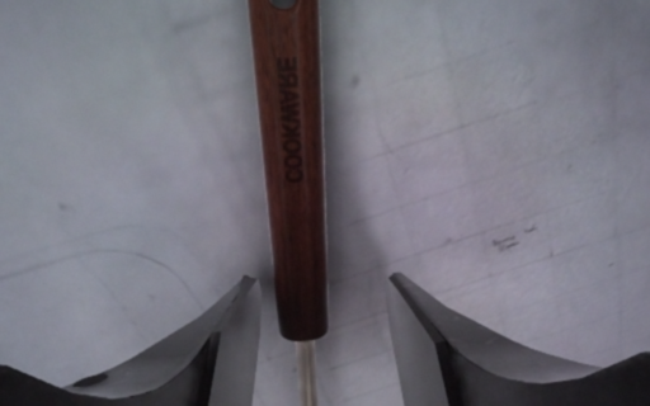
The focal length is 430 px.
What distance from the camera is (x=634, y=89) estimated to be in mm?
137

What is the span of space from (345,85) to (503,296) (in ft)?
0.337

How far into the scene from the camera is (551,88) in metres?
0.134

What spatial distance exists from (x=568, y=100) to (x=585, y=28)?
2.1 cm

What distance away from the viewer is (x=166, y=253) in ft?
0.477

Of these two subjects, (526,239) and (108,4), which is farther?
(526,239)

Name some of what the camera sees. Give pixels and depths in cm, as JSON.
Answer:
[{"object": "silver spatula", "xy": [286, 38], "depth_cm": 10.2}]

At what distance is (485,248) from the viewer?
15.7 cm

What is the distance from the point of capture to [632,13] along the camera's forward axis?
127 mm

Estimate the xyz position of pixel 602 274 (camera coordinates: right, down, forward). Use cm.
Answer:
(10.7, 2.8, 16.8)

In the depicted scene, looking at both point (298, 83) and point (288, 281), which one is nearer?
point (298, 83)

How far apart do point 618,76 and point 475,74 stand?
0.046m

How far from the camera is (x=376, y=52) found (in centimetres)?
12.4

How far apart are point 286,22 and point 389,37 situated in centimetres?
3.6

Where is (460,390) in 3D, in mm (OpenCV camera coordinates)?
(25, 35, 81)

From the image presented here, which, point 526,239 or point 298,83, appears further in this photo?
point 526,239

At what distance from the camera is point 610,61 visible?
13.2 centimetres

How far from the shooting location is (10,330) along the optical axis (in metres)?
0.152
